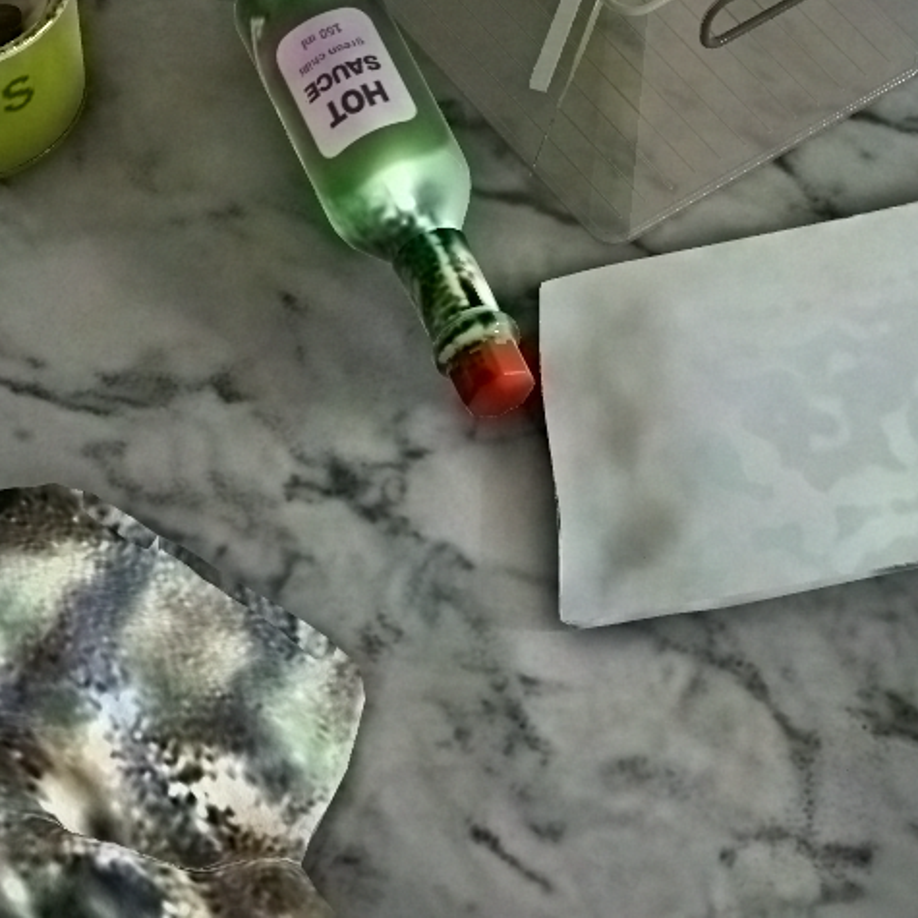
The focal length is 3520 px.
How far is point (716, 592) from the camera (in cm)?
107.1
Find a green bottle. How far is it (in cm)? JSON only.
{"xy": [370, 188], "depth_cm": 112.9}
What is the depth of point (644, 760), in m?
1.052
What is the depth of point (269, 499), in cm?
110.7
